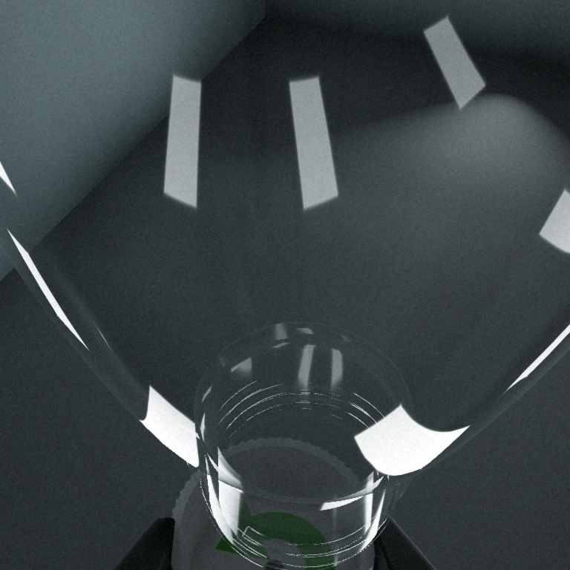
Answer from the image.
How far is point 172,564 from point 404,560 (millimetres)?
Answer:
approx 34 mm
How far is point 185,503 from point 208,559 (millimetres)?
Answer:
approx 15 mm
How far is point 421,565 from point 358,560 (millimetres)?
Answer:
approx 27 mm
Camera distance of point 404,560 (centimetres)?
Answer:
Maybe 8.8 cm.
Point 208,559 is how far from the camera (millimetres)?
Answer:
Depth: 113 mm.
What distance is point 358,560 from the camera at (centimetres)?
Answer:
The depth is 11.1 cm.
